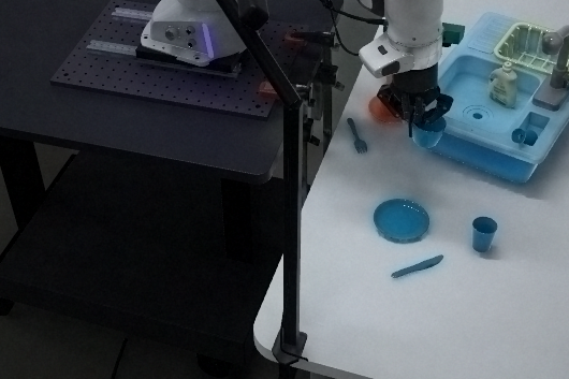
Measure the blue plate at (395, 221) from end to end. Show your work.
Physical size ≈ 9.8 cm
Edges: (373, 219), (429, 219)
Size in pixels = 429 - 373 = 56 px
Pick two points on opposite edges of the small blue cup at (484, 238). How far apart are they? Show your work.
Physical size ≈ 6.0 cm
Edges: (484, 217), (484, 252)
Size in pixels = 252 - 217 = 35 px
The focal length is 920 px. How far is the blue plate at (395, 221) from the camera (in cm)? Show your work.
Depth = focal length × physical size / size in pixels = 920 × 9.8 / 56 = 161.0 cm
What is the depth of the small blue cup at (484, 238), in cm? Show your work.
Depth = focal length × physical size / size in pixels = 920 × 6.0 / 35 = 157.7 cm
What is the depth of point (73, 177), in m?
2.478
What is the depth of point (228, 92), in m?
1.772
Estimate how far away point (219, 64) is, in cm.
178.3
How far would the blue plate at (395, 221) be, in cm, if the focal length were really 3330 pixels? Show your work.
Depth = focal length × physical size / size in pixels = 3330 × 9.8 / 56 = 582.8 cm
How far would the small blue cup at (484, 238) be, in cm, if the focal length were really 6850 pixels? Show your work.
Depth = focal length × physical size / size in pixels = 6850 × 6.0 / 35 = 1174.3 cm
